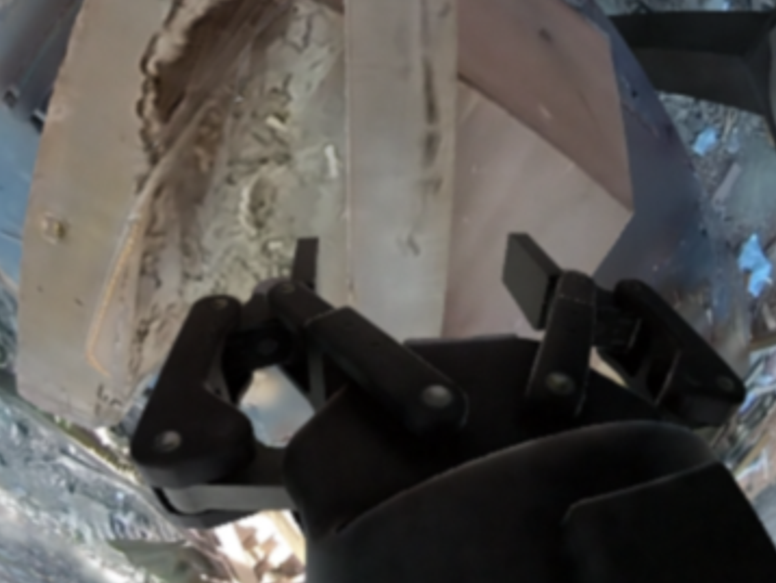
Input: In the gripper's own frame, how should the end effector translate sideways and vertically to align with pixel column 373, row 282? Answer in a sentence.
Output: Move the gripper 12 mm to the left and 31 mm down.
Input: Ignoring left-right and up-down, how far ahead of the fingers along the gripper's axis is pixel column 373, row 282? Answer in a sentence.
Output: Moving straight along its axis, the tool tip reaches the level of pixel column 373, row 282 after 27 mm.
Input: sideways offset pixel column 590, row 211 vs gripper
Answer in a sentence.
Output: Relative to the jaws, the side-to-side position of pixel column 590, row 211 is 114 mm to the right.
